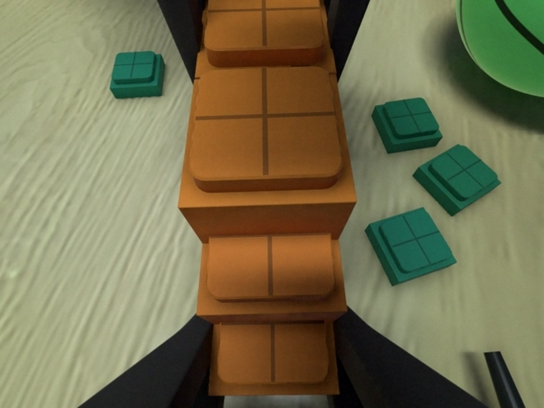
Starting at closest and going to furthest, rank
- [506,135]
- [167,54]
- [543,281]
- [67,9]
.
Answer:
[543,281], [506,135], [167,54], [67,9]

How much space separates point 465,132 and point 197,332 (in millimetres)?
204

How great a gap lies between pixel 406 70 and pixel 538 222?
0.13m

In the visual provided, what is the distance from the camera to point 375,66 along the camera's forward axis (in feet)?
0.74

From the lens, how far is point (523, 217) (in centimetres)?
16.9

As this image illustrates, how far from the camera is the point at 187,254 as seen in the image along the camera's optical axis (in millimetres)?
160

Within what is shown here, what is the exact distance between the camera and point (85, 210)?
17.2 cm

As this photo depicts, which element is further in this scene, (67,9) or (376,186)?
(67,9)

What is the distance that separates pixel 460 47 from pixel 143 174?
250 mm

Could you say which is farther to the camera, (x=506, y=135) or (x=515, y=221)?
(x=506, y=135)

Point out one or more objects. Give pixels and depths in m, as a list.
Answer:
- green square plate (398, 236): 0.148 m

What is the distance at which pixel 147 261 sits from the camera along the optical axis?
159 millimetres

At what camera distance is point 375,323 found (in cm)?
14.4

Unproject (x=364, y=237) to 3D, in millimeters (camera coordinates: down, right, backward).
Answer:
(18, 50, -164)

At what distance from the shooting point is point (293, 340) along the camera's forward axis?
7.4 centimetres

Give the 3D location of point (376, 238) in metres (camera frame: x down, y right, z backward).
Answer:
(0.017, 0.053, -0.153)

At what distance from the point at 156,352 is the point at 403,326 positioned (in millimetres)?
120

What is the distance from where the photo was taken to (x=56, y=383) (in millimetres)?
134
